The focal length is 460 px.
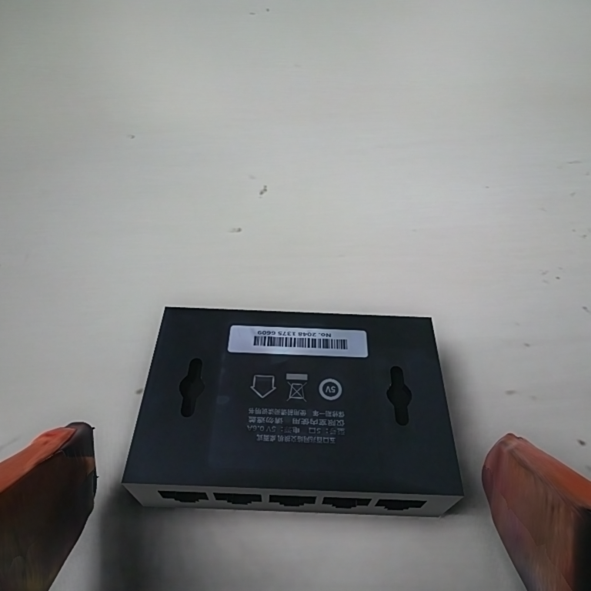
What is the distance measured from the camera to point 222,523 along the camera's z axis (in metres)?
0.126

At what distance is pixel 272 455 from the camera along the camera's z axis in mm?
114

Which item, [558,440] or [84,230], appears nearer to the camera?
[558,440]

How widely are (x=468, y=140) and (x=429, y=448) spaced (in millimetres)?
180

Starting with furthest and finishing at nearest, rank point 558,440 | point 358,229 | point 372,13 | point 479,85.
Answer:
1. point 372,13
2. point 479,85
3. point 358,229
4. point 558,440

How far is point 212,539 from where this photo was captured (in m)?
0.123

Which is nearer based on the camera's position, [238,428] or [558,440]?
[238,428]

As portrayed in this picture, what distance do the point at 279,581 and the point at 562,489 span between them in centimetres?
7.2

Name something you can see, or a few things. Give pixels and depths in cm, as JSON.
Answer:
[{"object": "black network box", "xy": [325, 393], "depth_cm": 12.5}]

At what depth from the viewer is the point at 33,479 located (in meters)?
0.092

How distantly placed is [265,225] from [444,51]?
198 mm

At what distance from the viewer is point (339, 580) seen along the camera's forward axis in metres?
0.118

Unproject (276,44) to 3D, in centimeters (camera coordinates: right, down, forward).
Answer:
(-1.2, -16.3, 29.9)

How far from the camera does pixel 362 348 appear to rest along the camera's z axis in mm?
134

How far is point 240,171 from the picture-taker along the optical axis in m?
0.218

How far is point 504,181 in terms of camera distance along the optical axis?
22.0cm

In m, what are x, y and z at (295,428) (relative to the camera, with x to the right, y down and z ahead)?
(0.000, 0.034, 0.119)

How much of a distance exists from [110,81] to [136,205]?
4.34 inches
